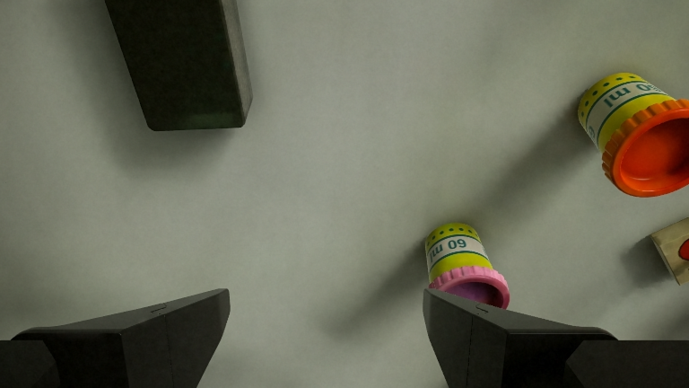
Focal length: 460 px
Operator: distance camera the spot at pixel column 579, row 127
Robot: 271 mm.
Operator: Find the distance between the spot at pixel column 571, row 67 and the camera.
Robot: 248 mm.
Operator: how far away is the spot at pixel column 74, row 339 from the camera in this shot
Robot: 110 mm.
